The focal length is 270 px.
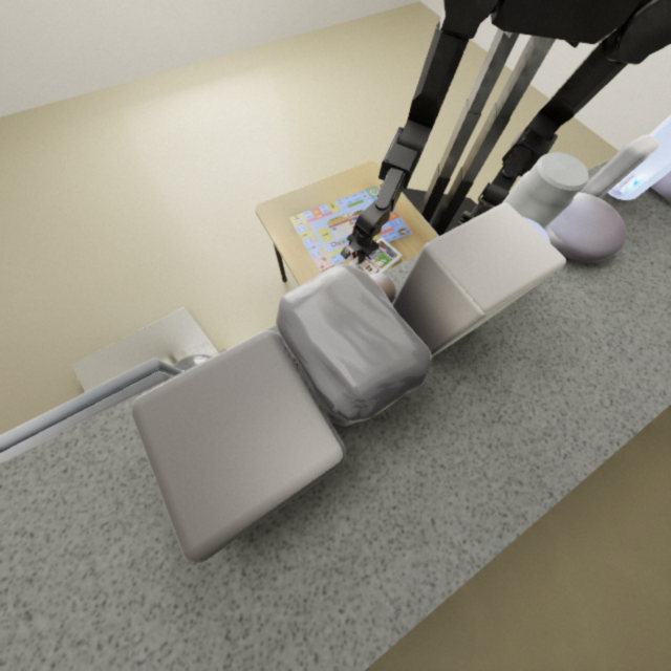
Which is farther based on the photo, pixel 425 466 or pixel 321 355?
pixel 425 466

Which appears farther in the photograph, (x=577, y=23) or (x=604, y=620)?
(x=604, y=620)

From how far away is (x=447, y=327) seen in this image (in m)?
0.361

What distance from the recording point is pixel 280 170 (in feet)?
6.228

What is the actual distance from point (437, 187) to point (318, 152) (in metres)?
1.229

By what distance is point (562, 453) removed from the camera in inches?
17.16

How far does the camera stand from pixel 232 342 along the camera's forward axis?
144.7 centimetres

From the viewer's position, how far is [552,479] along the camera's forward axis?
1.383 feet

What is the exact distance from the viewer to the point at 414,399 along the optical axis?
455 mm

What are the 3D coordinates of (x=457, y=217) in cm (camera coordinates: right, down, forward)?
(66.5, -64.2, 148.5)

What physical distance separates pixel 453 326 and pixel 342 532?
32.4 cm

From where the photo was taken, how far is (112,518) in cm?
37.8

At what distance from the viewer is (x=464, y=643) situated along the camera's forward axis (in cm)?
106.1

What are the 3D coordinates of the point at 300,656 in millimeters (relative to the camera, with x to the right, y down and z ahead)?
(-43, 397, 337)

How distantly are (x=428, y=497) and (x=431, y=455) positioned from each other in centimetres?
5.8

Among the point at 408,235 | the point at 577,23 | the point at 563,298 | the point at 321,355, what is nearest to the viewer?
the point at 321,355

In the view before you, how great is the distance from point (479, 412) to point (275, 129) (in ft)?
7.900
